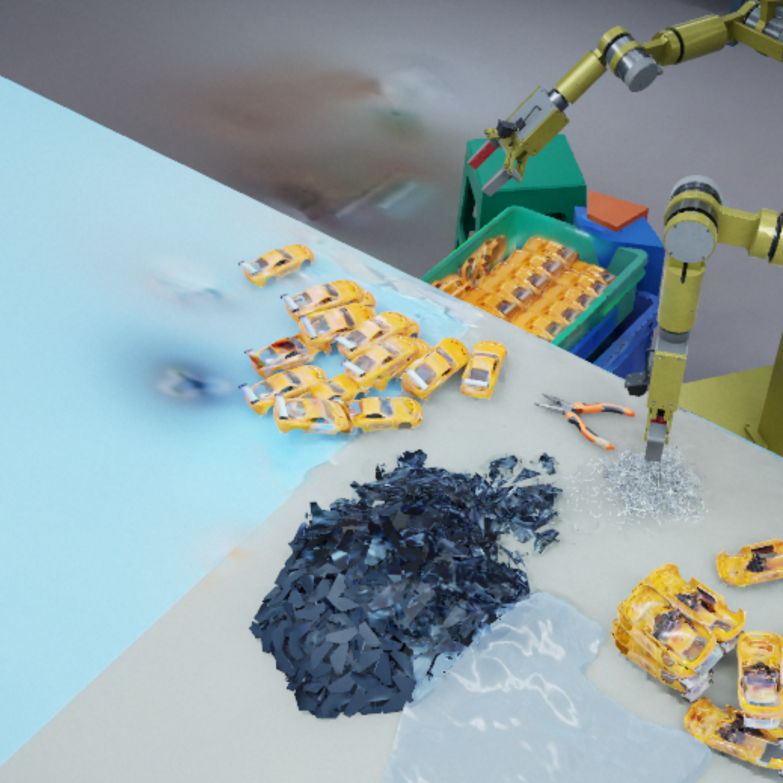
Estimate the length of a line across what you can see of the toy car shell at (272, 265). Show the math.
Real size ~ 13.1 cm
Endpoints: (244, 276), (312, 251)
Apparent size = sqrt((312 - 244)**2 + (276 - 251)**2) = 72 px
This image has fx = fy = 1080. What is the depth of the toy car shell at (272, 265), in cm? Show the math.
Distance = focal length * real size / apparent size = 1080 * 13.1 / 72 = 196.5 cm
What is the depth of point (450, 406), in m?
1.678
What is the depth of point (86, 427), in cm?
162.3
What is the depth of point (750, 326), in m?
2.947
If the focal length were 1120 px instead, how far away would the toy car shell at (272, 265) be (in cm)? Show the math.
Distance = focal length * real size / apparent size = 1120 * 13.1 / 72 = 203.8 cm
